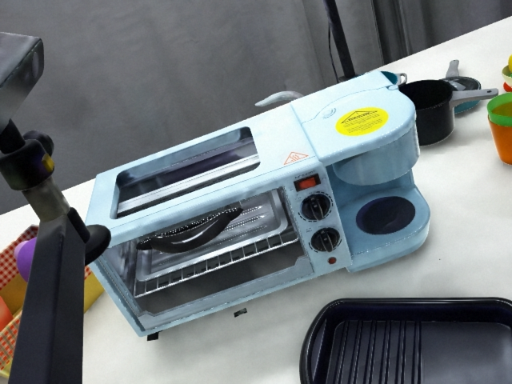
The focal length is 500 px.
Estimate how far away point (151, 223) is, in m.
0.597
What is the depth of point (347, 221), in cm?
73.6
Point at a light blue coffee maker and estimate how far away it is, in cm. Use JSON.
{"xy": [258, 182], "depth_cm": 59.3}
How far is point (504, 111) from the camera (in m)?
0.788
